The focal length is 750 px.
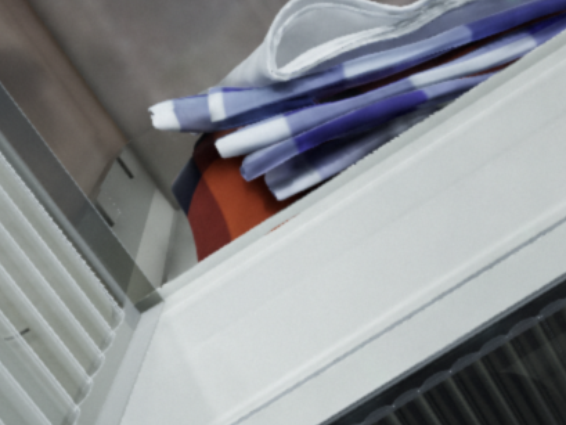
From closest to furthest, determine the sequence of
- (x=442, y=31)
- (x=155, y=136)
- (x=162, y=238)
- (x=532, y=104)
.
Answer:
(x=532, y=104) → (x=442, y=31) → (x=162, y=238) → (x=155, y=136)

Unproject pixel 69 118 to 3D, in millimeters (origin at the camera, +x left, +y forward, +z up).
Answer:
(125, 444, 55)

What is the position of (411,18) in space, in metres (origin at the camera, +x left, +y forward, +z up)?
(-0.044, 0.256, 0.066)

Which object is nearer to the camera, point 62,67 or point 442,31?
point 442,31

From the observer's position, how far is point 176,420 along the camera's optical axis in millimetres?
243

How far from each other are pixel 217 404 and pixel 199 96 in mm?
107

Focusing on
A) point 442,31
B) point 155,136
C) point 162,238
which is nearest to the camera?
point 442,31

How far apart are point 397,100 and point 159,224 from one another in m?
0.25

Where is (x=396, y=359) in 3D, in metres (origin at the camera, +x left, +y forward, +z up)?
(-0.037, 0.245, -0.048)

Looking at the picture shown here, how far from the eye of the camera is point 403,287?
237mm

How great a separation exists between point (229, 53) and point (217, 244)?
0.26 meters

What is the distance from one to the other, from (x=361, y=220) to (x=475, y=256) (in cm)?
3.9

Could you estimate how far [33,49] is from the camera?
0.45m

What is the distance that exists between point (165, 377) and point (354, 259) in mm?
70

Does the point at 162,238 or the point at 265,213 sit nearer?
the point at 265,213

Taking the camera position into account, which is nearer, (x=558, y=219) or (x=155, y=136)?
(x=558, y=219)

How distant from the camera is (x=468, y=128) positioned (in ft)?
0.74

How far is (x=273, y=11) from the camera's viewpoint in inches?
19.31

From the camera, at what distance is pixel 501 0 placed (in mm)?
259

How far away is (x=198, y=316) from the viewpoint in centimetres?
23.4

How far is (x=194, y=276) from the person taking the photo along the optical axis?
0.24 meters

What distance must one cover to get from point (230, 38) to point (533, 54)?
0.955 ft

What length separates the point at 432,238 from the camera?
234 mm
